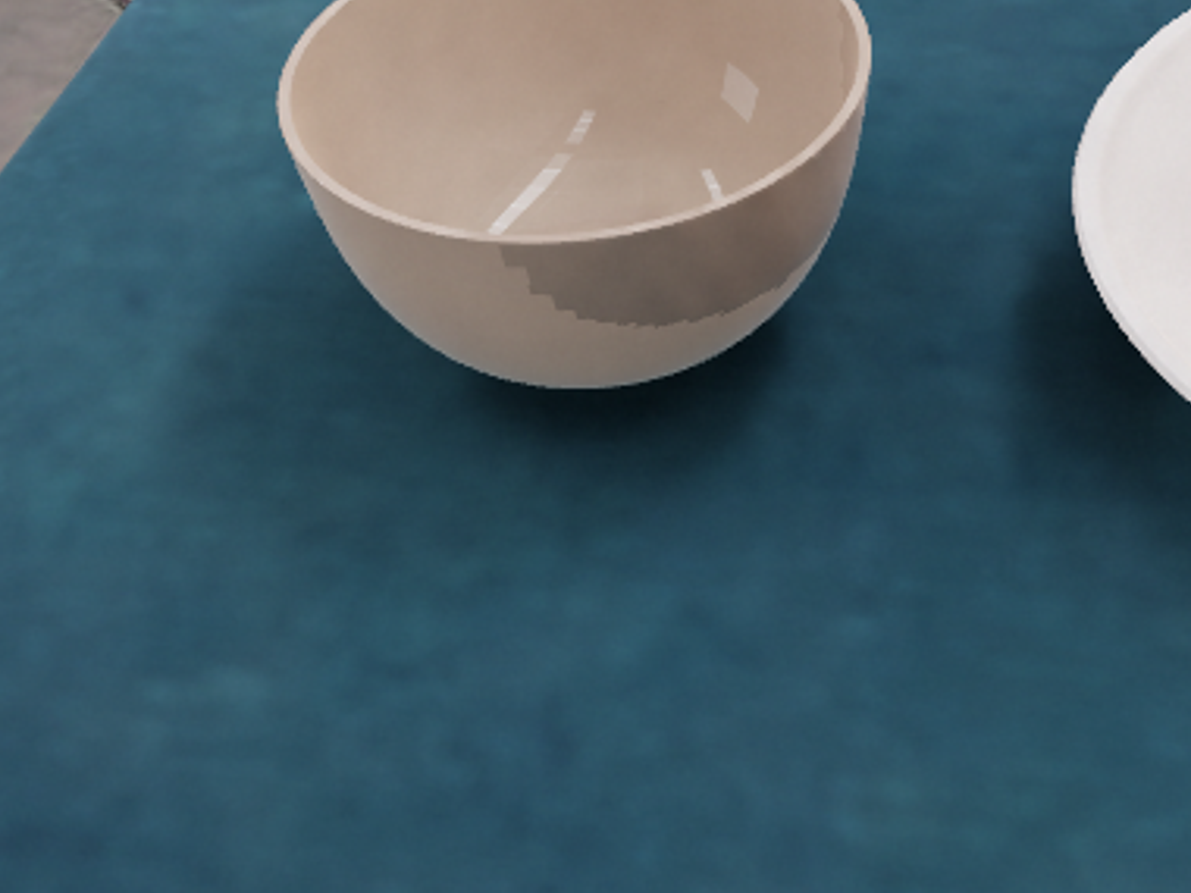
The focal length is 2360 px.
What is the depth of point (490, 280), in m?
0.432
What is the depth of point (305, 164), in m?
0.445
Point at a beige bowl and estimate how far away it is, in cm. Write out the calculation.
Pixel: (684, 183)
Edges: (292, 150), (855, 150)
Size in pixels = 855 - 292 = 563 px
Actual size ~ 11.3 cm
Distance = focal length * actual size / size in pixels = 2360 * 11.3 / 563 = 47.4 cm
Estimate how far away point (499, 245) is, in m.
0.424
